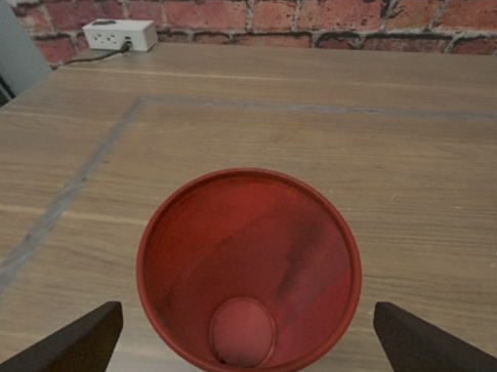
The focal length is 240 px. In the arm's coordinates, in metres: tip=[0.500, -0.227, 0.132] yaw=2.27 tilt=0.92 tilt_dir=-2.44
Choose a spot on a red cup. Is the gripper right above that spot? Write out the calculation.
Red cup: at (200, 278)
Spot straight below the gripper: (243, 360)
Gap right in the image ≈ -0.026 m
Gap up in the image ≈ 0.034 m
Image right, in the arm's axes = (cos(yaw), sin(yaw)) = (cos(2.27), sin(2.27)) = (-0.644, 0.765)
Image up, in the arm's axes = (-sin(yaw), cos(yaw)) = (-0.765, -0.644)
Move = gap right × image right + gap up × image up = -0.026 × (-0.644, 0.765) + 0.034 × (-0.765, -0.644) = (-0.009, -0.042) m
Goal = tip + move = (0.500, -0.227) + (-0.009, -0.042) = (0.491, -0.269) m
Length of the move = √((-0.009)² + (-0.042)²) = 0.043 m
Lined up (within 0.02 m)? 0.043 ≥ 0.02, so no
